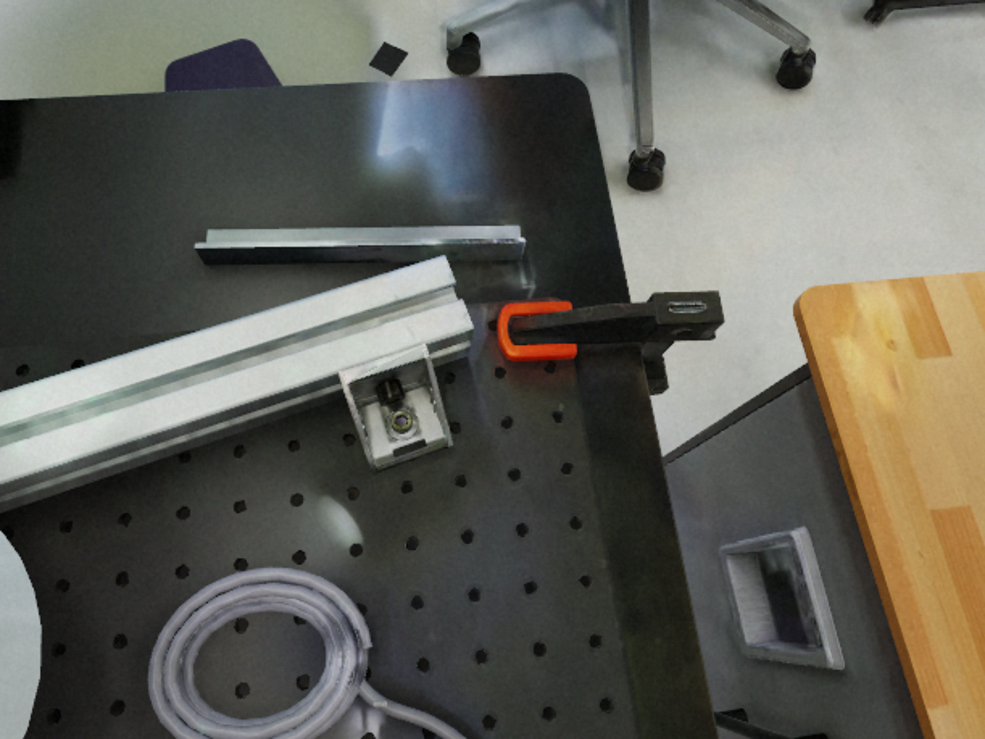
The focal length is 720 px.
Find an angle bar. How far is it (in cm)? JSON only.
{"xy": [287, 249], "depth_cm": 37.1}
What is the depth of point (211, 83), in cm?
119.6
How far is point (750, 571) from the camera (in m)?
0.73
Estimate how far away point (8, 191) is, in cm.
39.3
